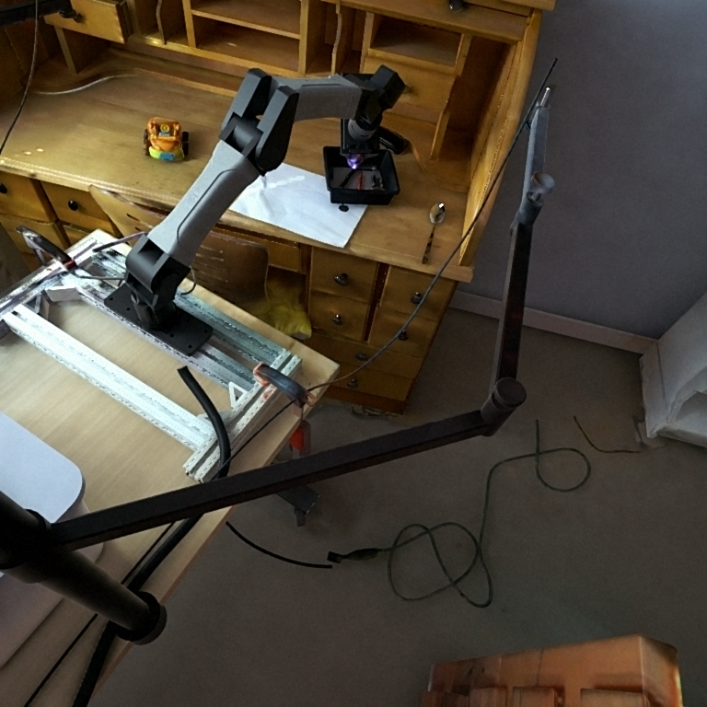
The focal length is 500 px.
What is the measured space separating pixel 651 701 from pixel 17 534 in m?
0.61

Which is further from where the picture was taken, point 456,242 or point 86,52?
point 86,52

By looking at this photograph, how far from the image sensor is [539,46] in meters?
1.26

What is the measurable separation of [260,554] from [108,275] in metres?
0.90

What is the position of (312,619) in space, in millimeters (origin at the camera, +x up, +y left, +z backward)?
(-736, 113, -1372)

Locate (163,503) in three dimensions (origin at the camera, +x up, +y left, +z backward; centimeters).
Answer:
(-11.7, 14.9, -38.8)

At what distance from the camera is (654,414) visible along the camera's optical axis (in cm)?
177.3

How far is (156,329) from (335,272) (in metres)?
0.48

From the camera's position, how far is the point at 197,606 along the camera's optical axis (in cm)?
135.8

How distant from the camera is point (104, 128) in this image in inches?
49.01

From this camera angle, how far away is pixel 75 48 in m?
1.29

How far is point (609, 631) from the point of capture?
1441mm

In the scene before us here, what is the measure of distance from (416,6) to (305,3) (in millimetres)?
252

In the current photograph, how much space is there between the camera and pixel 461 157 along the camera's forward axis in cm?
131.9

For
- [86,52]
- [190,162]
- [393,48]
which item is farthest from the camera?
[86,52]

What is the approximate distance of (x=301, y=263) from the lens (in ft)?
4.09

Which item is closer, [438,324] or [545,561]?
[438,324]
